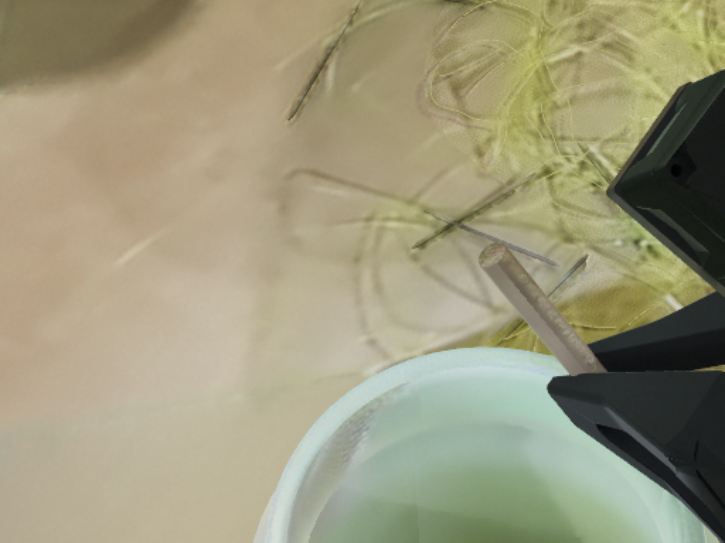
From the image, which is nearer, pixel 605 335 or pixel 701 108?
pixel 701 108

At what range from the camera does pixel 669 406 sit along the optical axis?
457 mm

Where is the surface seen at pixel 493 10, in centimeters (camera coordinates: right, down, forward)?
(4.2, -8.4, 76.7)

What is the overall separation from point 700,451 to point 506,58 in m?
0.333

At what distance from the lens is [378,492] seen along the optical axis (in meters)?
0.618

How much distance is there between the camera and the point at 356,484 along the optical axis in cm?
60.6

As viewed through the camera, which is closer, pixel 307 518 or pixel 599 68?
pixel 307 518

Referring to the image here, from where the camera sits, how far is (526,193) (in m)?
0.735

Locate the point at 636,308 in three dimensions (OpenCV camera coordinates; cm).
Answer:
(8.2, 1.1, 71.2)

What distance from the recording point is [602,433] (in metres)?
0.510

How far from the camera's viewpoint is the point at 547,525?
0.644m

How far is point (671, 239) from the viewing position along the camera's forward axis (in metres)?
0.399

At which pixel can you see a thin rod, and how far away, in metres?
[504,272], 0.487 metres

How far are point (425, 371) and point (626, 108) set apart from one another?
21.1 cm

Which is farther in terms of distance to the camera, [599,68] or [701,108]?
[599,68]

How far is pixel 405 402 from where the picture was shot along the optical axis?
22.28 inches

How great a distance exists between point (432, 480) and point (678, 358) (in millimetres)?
152

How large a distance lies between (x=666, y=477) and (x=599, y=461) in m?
0.097
